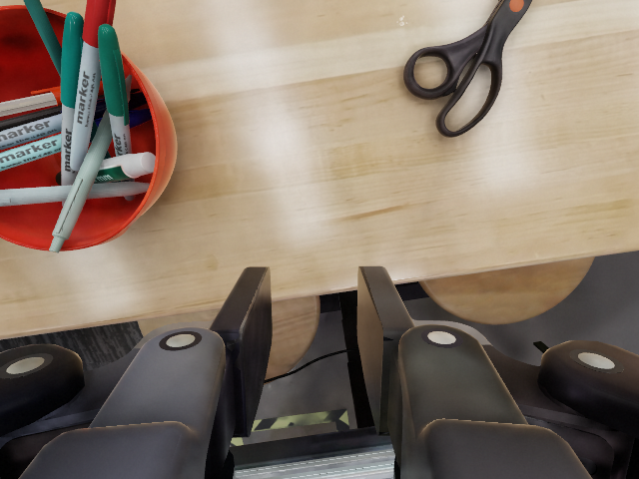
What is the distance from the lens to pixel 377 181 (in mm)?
309

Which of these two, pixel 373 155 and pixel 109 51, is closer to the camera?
pixel 109 51

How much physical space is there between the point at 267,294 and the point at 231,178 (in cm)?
23.2

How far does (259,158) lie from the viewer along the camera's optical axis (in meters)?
0.304

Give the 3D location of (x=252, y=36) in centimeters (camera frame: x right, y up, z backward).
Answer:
(-5.1, 15.4, -28.4)

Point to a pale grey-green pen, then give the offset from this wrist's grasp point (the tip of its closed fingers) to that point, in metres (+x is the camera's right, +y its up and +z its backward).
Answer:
(95, 155), offset (-0.146, 0.073, -0.144)

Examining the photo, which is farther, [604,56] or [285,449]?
[285,449]

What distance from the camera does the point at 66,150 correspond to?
0.807ft

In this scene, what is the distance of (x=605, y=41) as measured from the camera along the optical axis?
28.8cm

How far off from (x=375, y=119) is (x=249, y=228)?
0.448 ft

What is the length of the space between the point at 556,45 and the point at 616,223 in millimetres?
156

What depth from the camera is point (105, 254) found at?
32.0cm

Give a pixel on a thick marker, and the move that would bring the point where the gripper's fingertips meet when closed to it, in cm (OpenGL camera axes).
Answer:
[110,172], offset (-13.7, 6.2, -14.6)

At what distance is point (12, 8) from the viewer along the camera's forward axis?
205 millimetres

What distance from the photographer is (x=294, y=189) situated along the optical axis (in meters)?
0.310

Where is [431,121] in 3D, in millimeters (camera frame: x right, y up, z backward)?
(90, 94, -299)

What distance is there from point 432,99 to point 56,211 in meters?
0.297

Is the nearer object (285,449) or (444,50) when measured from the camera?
(444,50)

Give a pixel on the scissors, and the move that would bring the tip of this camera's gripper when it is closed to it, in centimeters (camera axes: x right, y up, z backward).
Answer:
(505,15), offset (13.5, 17.9, -16.8)

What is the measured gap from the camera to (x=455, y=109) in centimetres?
29.7
